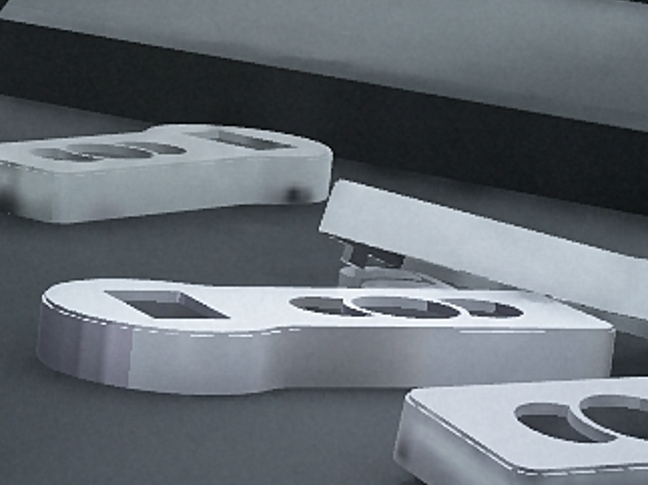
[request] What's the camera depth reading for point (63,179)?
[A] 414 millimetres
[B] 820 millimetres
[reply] A
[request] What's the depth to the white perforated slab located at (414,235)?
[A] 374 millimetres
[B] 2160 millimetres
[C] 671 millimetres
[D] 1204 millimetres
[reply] A
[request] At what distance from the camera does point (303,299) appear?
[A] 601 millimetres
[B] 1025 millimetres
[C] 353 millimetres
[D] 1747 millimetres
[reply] C
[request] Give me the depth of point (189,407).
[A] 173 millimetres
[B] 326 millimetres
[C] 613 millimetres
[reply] B
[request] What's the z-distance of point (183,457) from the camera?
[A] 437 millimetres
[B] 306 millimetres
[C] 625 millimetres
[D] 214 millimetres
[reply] B
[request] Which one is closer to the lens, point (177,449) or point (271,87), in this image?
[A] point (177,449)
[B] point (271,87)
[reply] A
